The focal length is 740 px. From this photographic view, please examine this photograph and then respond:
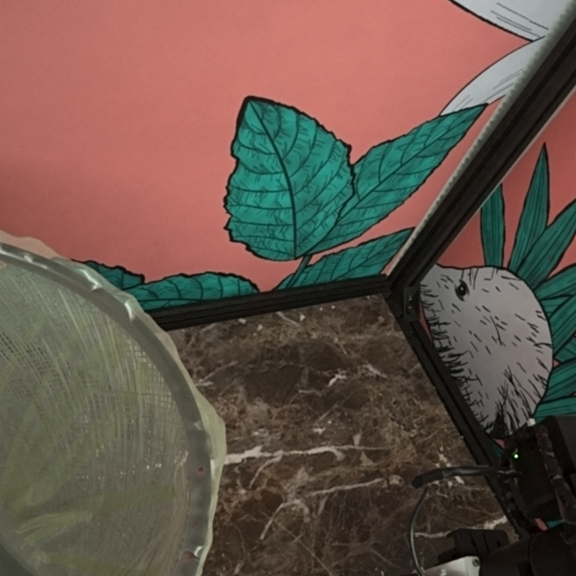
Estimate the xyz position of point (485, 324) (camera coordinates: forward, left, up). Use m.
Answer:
(0.853, -0.233, -0.043)

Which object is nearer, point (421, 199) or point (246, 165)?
point (246, 165)

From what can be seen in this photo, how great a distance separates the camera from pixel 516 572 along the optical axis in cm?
52.2

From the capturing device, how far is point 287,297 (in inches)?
33.84

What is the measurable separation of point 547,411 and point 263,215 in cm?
37.5

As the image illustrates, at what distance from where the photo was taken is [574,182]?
0.724 metres

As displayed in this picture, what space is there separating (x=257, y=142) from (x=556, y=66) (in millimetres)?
300

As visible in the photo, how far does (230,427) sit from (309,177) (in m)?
0.254

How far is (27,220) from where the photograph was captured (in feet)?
2.024

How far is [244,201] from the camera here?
28.04 inches

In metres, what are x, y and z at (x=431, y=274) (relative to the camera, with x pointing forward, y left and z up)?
(0.926, -0.183, 0.017)

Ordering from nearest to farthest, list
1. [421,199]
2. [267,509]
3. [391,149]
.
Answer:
1. [267,509]
2. [391,149]
3. [421,199]

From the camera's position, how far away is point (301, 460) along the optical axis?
2.345 ft

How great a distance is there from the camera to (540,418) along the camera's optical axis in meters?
0.794

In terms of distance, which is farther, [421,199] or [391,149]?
[421,199]

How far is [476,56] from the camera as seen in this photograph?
2.229ft

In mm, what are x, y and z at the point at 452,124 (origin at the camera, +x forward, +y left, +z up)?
(750, -169, 167)

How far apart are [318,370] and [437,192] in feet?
0.815

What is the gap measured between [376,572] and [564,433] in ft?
0.814

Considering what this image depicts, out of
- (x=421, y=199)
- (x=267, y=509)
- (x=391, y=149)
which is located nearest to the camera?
(x=267, y=509)

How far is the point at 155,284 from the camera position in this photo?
29.89 inches

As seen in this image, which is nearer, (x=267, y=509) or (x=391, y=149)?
(x=267, y=509)

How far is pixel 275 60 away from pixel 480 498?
0.485 meters
